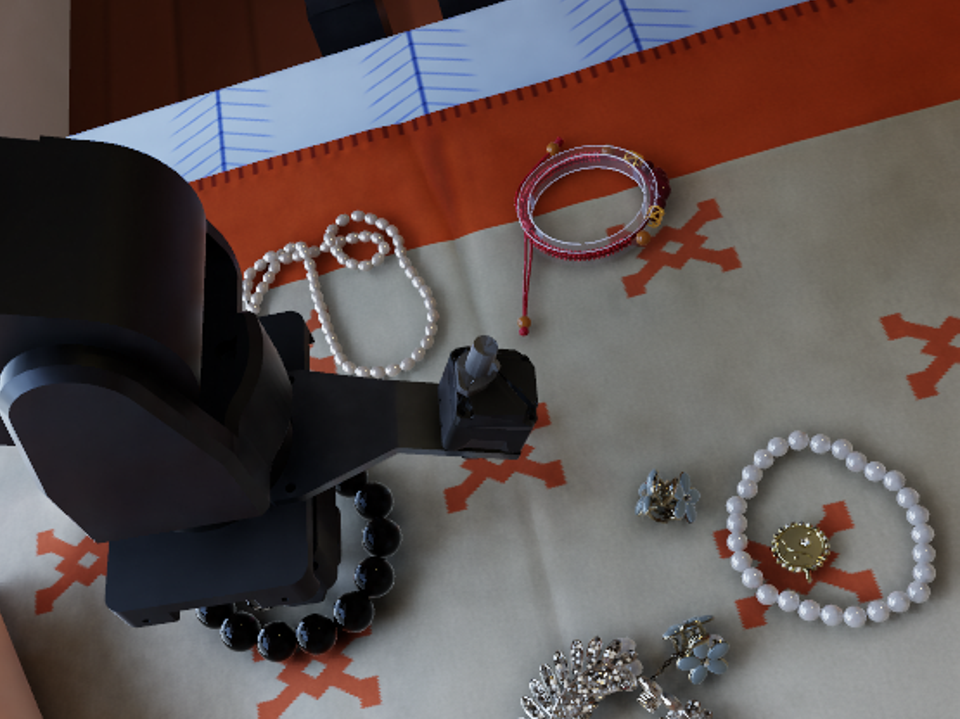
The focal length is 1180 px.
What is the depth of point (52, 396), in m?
0.281
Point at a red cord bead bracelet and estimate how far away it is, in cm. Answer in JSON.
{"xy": [661, 187], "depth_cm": 50.6}
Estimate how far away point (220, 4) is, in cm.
186.2
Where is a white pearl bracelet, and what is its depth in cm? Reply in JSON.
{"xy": [915, 514], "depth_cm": 41.0}
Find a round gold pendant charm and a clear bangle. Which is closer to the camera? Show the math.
Round gold pendant charm: at (803, 543), depth ≈ 41.7 cm
Clear bangle: at (599, 154), depth ≈ 52.3 cm
Depths: 41.7 < 52.3
Answer: round gold pendant charm
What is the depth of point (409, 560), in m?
0.460
